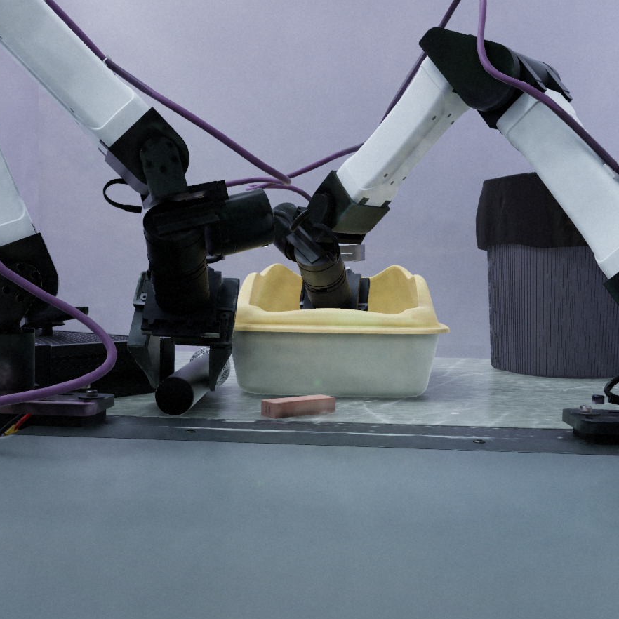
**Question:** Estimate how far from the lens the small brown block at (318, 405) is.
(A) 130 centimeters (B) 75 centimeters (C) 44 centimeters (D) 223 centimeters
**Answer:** B

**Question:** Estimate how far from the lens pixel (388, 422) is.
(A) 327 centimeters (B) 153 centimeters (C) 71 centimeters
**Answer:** C

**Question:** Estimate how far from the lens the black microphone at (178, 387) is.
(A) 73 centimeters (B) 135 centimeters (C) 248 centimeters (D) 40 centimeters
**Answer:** A

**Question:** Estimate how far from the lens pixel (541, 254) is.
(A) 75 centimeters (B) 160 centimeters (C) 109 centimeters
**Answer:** C

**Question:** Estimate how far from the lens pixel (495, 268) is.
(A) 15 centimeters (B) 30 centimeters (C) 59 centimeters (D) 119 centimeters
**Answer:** D

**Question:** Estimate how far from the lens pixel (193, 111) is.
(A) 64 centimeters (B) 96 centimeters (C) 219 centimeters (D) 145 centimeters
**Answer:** D

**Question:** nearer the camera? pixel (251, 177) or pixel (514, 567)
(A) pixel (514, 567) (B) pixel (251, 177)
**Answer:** A

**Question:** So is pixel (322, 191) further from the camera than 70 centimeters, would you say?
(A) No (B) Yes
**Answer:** B

